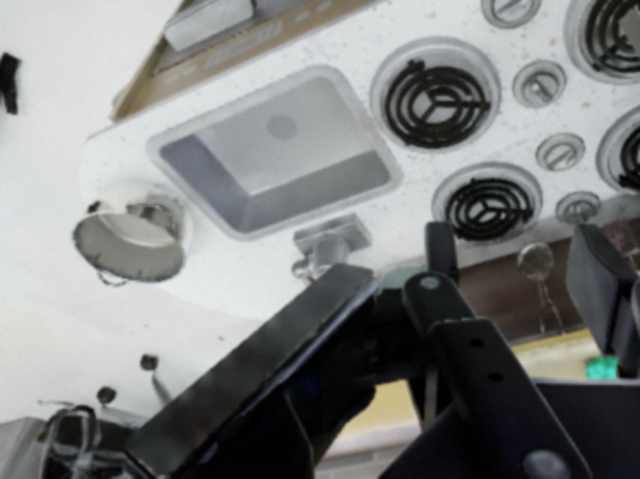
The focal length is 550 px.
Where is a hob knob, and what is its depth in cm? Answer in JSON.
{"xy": [512, 2], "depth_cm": 48.1}
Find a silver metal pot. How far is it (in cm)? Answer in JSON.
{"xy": [129, 230], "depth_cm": 71.4}
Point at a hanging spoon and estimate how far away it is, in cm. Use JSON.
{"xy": [541, 257], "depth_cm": 64.9}
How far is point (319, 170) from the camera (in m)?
0.724
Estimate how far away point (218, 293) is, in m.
0.815
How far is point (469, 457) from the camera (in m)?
0.080
